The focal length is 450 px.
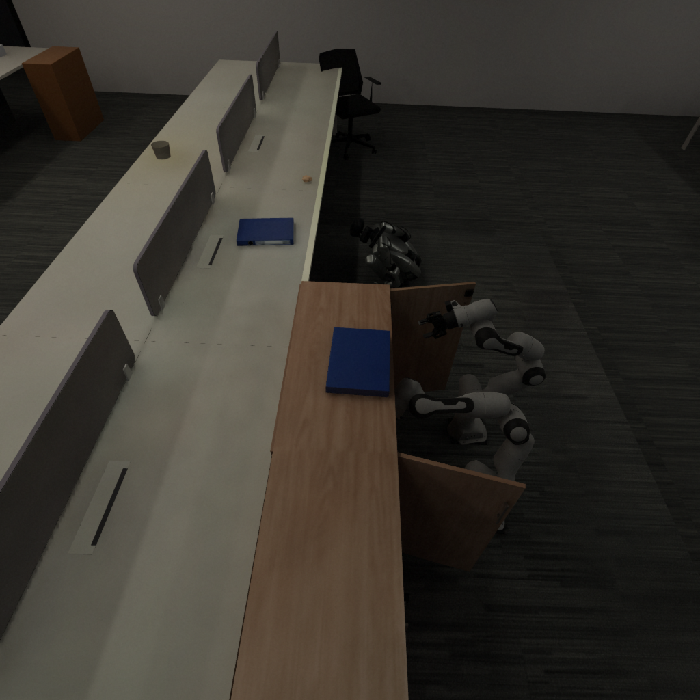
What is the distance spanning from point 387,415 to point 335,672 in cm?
77.0

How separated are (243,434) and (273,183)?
6.513 feet

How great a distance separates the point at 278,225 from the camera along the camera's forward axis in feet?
8.635

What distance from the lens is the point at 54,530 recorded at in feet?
4.714

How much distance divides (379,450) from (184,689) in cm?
82.6

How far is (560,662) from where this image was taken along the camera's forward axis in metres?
1.865

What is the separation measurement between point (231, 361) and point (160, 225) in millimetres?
749

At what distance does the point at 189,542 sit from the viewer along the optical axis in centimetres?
142.3

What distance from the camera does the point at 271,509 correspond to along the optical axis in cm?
136.0

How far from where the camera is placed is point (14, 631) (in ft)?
4.088

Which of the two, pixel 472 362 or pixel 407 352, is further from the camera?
pixel 472 362

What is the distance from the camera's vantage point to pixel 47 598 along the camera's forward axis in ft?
4.280

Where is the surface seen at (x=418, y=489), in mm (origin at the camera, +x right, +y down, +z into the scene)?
(247, 508, 1645)

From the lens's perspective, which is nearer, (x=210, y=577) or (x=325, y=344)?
(x=210, y=577)

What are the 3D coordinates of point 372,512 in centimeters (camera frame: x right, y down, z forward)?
(6.9, 48.9, 136.3)

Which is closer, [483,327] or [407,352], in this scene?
[483,327]

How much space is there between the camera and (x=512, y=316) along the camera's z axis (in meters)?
3.324
